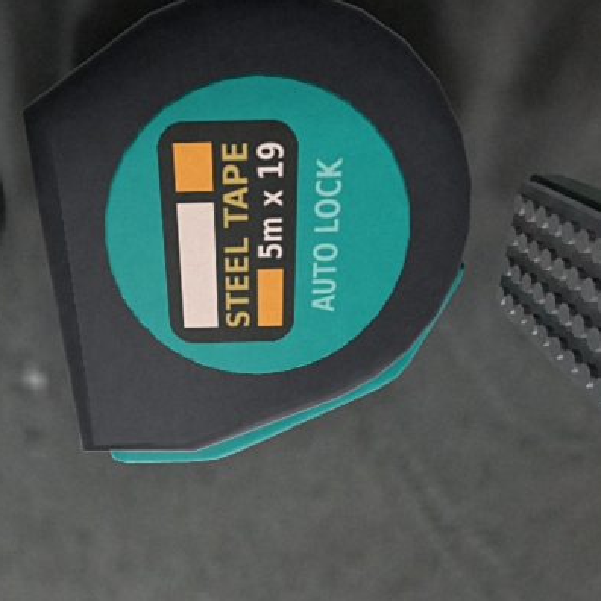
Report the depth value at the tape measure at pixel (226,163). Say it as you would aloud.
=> ninety-seven millimetres
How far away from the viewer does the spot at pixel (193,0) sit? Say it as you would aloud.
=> ninety-two millimetres
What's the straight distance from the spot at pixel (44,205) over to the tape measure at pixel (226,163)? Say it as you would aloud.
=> thirty millimetres
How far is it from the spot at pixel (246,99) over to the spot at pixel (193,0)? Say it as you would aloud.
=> fifteen millimetres
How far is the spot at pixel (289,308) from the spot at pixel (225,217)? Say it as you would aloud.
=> nineteen millimetres
